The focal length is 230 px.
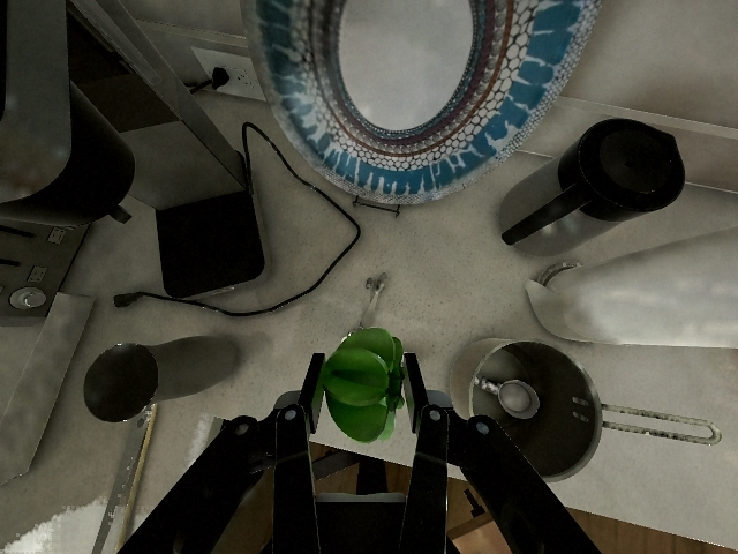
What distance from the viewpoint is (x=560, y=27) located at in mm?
268

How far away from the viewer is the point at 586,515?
3.733ft

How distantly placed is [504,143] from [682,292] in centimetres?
27.6

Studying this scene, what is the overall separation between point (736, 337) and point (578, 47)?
1.132ft

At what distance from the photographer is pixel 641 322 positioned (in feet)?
0.922

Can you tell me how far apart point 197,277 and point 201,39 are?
1.405ft

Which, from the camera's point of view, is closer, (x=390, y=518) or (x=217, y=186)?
(x=390, y=518)

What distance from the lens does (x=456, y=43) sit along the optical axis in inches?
11.44

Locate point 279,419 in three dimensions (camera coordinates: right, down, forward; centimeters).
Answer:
(-3.8, 6.1, 10.0)

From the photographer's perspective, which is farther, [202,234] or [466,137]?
[202,234]

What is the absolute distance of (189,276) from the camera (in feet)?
1.304

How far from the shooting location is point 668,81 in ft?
1.143

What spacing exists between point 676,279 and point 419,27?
0.409m

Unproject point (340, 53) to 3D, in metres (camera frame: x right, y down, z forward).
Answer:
(-0.039, -0.305, 0.317)

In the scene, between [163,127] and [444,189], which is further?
[444,189]

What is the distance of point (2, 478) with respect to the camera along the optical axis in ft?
1.131

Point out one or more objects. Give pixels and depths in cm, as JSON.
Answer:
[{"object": "white paper towel roll", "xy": [625, 299], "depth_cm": 29.0}, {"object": "silver cup", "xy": [205, 359], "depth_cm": 32.8}, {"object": "long light-grey bar", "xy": [20, 443], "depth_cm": 35.4}]

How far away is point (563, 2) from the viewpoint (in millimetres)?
255
